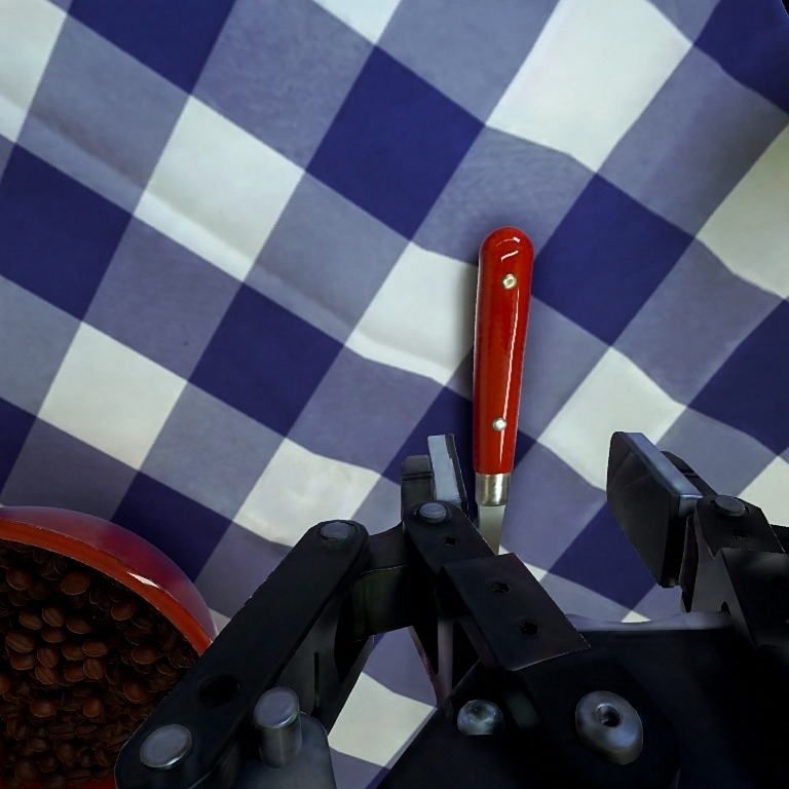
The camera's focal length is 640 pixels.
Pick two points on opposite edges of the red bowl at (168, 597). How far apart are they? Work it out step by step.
Real span ~ 7.8 cm
Opposite edges: (18, 506), (214, 622)
Apparent span = sqrt((214 - 18)**2 + (622 - 506)**2) = 228 px
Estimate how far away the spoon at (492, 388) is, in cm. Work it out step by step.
Real span ~ 1.6 cm
Opposite edges: (473, 387), (520, 391)
Apparent span = sqrt((520 - 473)**2 + (391 - 387)**2) = 47 px
Depth = focal length * real span / apparent span = 640 * 1.6 / 47 = 21.8 cm
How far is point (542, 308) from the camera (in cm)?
22.1
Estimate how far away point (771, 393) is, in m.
0.232
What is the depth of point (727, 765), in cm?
7.0
